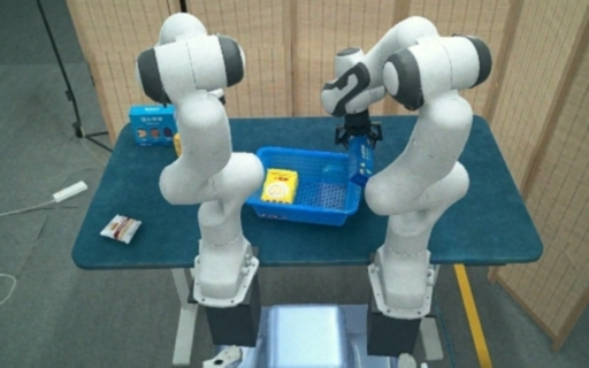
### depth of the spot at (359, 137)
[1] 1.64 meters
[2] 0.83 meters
[1]

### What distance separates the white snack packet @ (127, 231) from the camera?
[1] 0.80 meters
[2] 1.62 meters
[2]

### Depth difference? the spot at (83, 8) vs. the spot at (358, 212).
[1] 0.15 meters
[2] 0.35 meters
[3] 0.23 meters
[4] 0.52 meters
[4]

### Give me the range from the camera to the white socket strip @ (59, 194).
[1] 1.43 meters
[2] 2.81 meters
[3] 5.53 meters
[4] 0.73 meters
[2]

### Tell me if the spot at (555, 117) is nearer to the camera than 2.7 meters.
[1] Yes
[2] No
[1]

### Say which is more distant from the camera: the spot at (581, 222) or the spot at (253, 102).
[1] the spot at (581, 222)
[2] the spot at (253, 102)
[2]

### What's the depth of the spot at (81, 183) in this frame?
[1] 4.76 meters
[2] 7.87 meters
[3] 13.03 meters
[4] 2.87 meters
[4]

